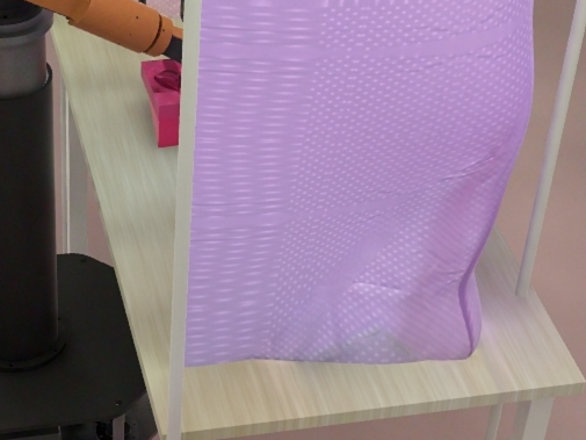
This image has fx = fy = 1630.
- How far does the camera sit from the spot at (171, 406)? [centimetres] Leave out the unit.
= 229
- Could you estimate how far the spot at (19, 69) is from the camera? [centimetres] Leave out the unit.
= 259
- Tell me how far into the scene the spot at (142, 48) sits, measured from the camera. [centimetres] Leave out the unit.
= 226
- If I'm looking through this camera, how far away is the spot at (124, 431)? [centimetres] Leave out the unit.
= 303
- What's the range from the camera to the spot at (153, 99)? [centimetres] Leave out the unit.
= 292
